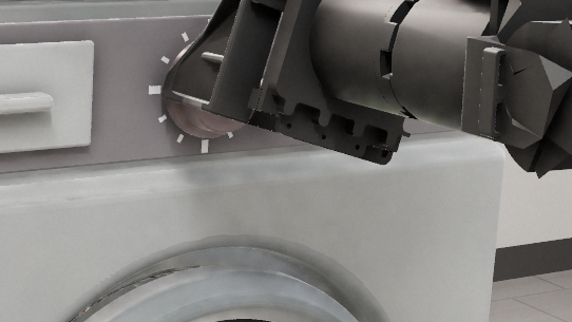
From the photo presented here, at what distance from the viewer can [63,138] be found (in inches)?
31.72

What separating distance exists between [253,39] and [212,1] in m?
0.090

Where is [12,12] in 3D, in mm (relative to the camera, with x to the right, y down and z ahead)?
(-122, -67, 784)

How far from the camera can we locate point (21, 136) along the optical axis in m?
0.793

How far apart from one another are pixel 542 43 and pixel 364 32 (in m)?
0.113

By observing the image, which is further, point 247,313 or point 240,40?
point 247,313

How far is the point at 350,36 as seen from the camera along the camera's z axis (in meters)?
0.725

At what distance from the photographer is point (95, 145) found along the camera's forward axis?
2.695 feet

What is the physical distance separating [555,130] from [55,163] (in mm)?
280

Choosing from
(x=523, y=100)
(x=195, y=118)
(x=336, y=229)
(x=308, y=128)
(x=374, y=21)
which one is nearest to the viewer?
(x=523, y=100)

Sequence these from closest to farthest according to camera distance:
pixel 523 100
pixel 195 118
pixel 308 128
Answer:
pixel 523 100 < pixel 308 128 < pixel 195 118

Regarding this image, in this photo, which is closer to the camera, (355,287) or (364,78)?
(364,78)

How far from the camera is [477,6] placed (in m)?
0.680

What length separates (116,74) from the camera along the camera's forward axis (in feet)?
2.687

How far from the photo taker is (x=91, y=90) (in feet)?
2.652

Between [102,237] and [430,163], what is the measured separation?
197 millimetres

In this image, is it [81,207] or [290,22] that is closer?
[290,22]

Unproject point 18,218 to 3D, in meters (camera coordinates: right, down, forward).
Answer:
(-0.120, 0.026, 0.790)

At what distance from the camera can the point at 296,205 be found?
2.883 ft

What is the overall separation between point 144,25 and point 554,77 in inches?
10.62

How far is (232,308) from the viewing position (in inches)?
33.10

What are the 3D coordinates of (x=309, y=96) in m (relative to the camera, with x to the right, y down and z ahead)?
(0.010, -0.028, 0.754)

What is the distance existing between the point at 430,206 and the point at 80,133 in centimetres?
21.2
